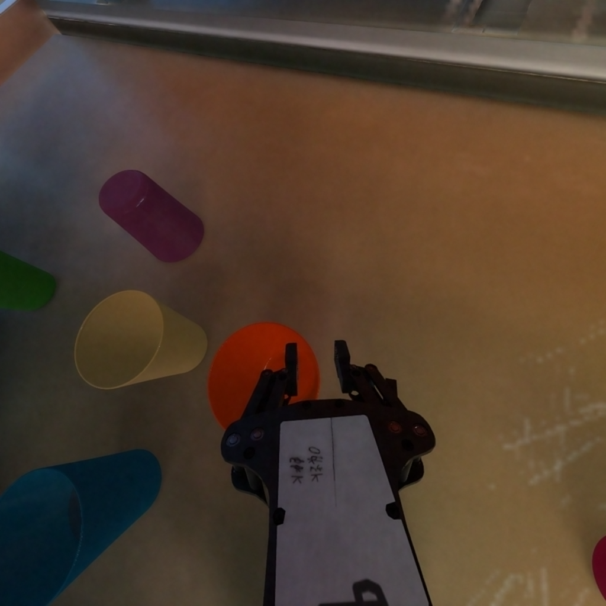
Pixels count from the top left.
Input: Next, the distance between point x=295, y=584 and the purple plastic cup @ x=142, y=202.
a: 47 centimetres
b: 77 centimetres
c: 125 centimetres
d: 29 centimetres
Output: d
Input: What's the depth of the purple plastic cup @ x=142, y=202 in this frame?
a: 5 centimetres
b: 8 centimetres
c: 14 centimetres
d: 23 centimetres
Output: d
Input: Depth-wise, the yellow plastic cup @ x=164, y=338 or point x=299, y=563: which comes first?
a: the yellow plastic cup @ x=164, y=338
b: point x=299, y=563
Output: b
Input: which is deeper point x=310, y=495 or point x=363, y=603
a: point x=310, y=495
b: point x=363, y=603
Output: a
Input: Is point x=295, y=584 or point x=264, y=448 the nearer one?
a: point x=264, y=448
b: point x=295, y=584
Output: b
Input: Point x=258, y=393 is further than point x=327, y=519 by how much? No need to be exact.
Output: 5 centimetres.
